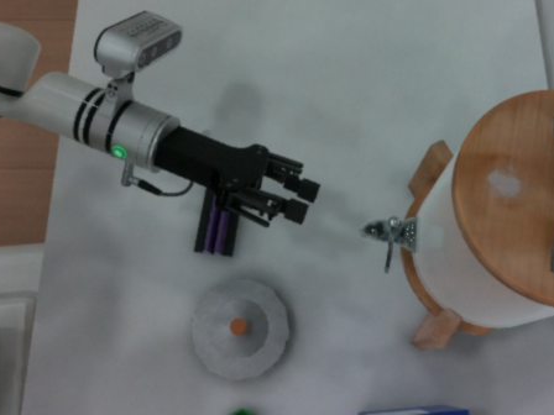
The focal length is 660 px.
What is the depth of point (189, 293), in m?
0.732
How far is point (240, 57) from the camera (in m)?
0.838
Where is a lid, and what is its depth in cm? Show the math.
Pixel: (236, 339)
Endpoints: (221, 376), (258, 283)
Span in pixels = √((258 - 221)² + (376 - 283)²) = 100 px
Actual span ≈ 10.1 cm
Depth = focal length × actual span / span in pixels = 660 × 10.1 / 100 = 66.7 cm
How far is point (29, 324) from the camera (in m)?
1.092
